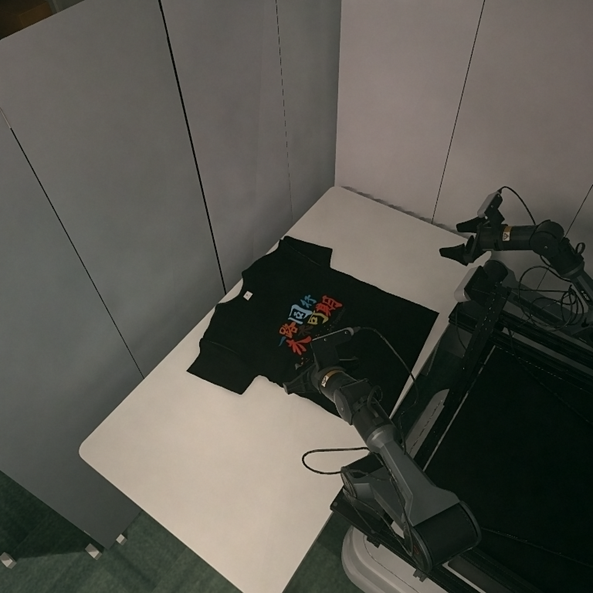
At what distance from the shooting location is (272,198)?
1675 millimetres

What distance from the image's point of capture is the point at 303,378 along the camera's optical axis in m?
1.016

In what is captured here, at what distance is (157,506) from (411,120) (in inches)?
49.98

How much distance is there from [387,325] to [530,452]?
47.8 cm

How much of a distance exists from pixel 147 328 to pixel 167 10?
782 mm

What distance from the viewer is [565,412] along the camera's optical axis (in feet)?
4.122

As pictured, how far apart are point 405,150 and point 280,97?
1.436ft

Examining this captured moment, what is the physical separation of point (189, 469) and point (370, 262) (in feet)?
2.651

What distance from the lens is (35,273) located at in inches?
40.08

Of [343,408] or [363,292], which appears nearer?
[343,408]

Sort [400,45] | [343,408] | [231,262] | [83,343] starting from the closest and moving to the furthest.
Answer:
[343,408] → [83,343] → [400,45] → [231,262]

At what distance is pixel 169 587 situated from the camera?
172.9cm

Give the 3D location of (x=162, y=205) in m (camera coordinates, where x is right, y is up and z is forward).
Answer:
(-0.324, 0.221, 1.233)

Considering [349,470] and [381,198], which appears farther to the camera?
[381,198]

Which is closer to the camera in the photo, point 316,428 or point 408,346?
point 316,428

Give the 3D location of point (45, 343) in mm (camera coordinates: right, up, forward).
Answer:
(-552, -104, 1120)

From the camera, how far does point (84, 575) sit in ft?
5.776

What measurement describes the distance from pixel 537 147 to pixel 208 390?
3.603 ft

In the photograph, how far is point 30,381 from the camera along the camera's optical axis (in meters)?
1.132

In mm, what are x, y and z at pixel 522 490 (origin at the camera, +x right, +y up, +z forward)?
(507, -436, 1145)

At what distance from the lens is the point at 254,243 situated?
170.3 cm

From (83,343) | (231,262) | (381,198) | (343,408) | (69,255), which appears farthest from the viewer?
(381,198)

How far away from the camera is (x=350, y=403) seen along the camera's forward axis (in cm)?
86.1
